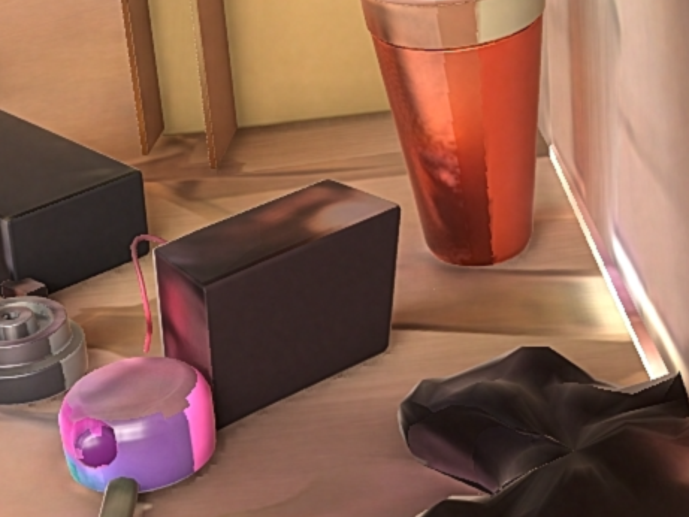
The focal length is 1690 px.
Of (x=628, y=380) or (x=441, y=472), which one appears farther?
(x=628, y=380)

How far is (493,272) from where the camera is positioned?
2.767ft

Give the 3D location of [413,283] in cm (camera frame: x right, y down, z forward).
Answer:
(3.4, 1.2, 84.2)

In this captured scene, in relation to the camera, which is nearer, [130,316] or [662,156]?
[662,156]

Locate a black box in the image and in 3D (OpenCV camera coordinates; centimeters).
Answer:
(48,200), at (-14.9, -2.9, 84.8)

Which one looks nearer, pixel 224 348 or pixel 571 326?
pixel 224 348

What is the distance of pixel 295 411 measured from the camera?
741 mm

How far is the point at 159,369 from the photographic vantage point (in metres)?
0.71

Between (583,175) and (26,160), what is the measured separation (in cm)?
29.4

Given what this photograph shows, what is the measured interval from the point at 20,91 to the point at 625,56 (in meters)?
0.53

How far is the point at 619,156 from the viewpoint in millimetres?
784

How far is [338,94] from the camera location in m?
1.04

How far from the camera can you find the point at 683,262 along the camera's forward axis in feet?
2.24

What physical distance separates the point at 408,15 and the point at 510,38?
0.05 meters

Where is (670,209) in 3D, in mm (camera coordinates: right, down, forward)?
(133, -20, 696)

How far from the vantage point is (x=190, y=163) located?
3.302ft

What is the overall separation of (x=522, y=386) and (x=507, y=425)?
3.1cm

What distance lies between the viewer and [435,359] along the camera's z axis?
77.1 centimetres
